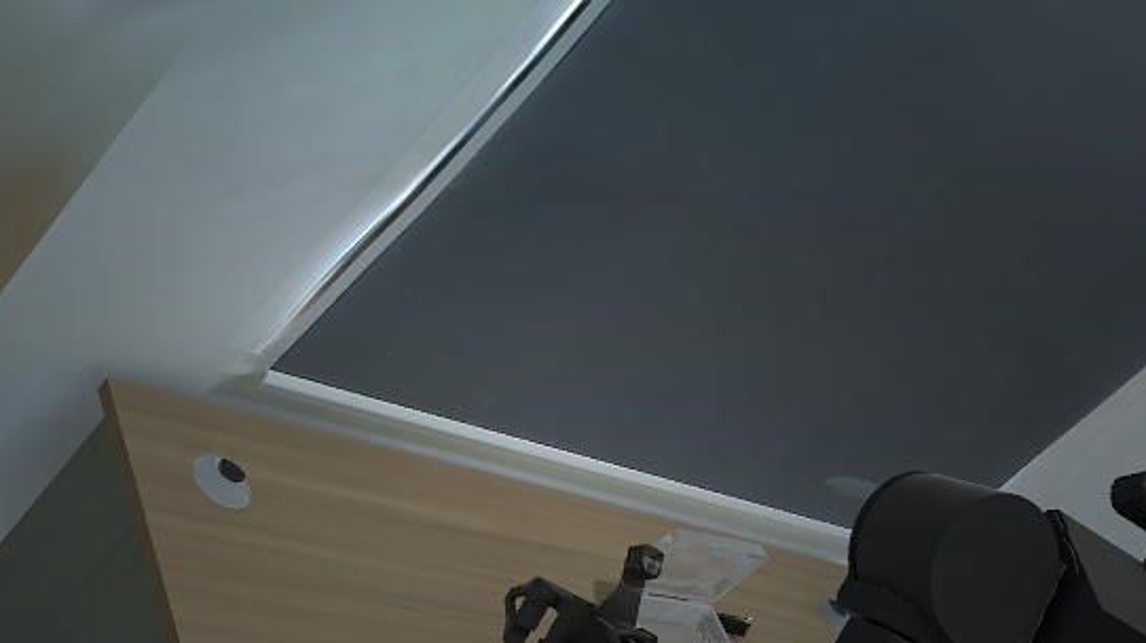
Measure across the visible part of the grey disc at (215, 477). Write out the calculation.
Physical size ≈ 6.0 cm
Edge pixels: (194, 467), (249, 494)
Apparent size = sqrt((249 - 194)^2 + (494 - 467)^2) = 61 px
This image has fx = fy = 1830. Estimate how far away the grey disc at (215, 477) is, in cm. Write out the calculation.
Depth = focal length * physical size / apparent size = 1830 * 6.0 / 61 = 180.0 cm
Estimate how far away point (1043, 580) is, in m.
1.366
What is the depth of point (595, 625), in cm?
161.1
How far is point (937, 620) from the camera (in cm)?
132.6
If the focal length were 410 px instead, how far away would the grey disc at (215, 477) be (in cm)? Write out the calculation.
Depth = focal length * physical size / apparent size = 410 * 6.0 / 61 = 40.3 cm
